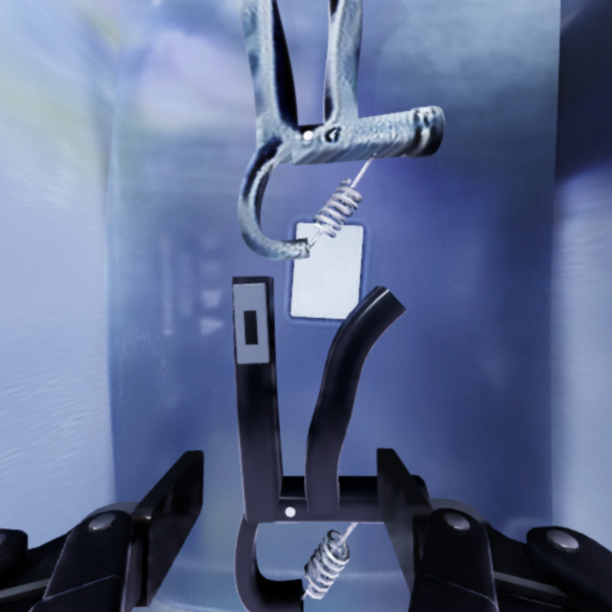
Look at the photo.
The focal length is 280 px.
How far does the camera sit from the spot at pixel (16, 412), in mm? Depth: 103 millimeters.
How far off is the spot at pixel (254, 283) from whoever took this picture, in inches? Approximately 4.6 inches.
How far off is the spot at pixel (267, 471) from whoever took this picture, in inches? It's roughly 4.8 inches from the lens.
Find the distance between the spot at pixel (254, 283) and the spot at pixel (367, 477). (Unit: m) Somewhere around 0.103 meters.
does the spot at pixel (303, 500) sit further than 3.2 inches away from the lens Yes
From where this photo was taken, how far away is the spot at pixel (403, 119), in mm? The camera is 112 millimeters from the spot at pixel (403, 119).
